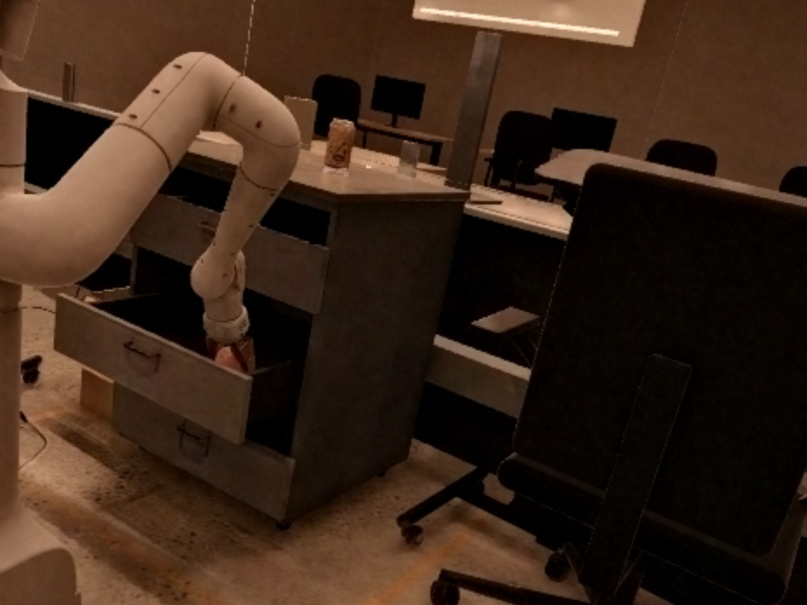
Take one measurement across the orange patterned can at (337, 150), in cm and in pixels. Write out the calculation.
Actual size ≈ 12.5 cm
Opposite edges: (335, 169), (343, 119)
Size in pixels = √((343 - 335)² + (169 - 119)²) = 51 px
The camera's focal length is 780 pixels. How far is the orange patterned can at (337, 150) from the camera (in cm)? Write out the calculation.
Distance from the camera = focal length · actual size / size in pixels = 780 · 12.5 / 51 = 191.2 cm
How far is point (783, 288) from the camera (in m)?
1.05
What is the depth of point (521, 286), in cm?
215.3
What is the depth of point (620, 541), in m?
1.21
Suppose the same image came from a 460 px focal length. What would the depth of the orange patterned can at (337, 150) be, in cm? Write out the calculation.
Distance from the camera = focal length · actual size / size in pixels = 460 · 12.5 / 51 = 112.7 cm
